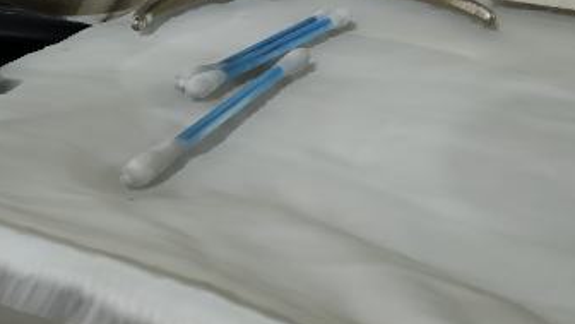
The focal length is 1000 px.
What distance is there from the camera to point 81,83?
0.745 ft

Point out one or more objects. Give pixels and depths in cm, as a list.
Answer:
- blue cotton swab (201, 127): 19.7 cm
- silver nippers (158, 4): 27.6 cm

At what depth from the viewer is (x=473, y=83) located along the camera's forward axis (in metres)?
0.236

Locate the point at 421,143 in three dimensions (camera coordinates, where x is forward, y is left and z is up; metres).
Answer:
(0.203, -0.028, 0.004)

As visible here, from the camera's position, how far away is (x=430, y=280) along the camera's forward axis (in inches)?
5.79

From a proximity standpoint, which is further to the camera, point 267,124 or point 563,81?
point 563,81

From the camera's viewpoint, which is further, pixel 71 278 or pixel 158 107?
pixel 158 107

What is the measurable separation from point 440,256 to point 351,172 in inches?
1.29

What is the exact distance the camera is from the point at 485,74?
0.791ft

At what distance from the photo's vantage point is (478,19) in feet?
0.907

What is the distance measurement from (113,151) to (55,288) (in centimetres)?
6.3

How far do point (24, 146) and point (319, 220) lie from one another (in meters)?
0.057

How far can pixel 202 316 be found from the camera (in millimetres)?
124

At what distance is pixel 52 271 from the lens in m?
0.135

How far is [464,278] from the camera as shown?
0.158 meters

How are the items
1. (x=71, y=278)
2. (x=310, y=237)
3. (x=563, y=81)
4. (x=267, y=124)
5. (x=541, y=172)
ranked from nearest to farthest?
(x=71, y=278) < (x=310, y=237) < (x=541, y=172) < (x=267, y=124) < (x=563, y=81)

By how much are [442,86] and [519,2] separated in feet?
0.246

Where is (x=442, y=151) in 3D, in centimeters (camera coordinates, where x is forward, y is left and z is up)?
(20.0, -3.1, 0.2)
